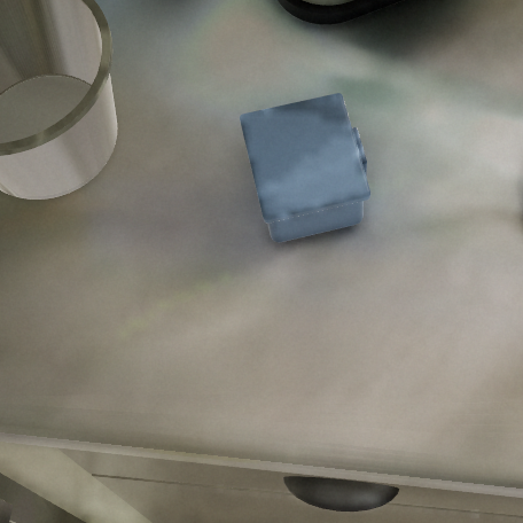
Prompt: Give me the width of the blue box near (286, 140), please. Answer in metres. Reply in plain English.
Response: The breadth of the blue box near (286, 140) is about 0.074 metres.

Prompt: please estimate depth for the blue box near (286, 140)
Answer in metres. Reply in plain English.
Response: The picture puts the blue box near (286, 140) at a depth of 0.672 metres.

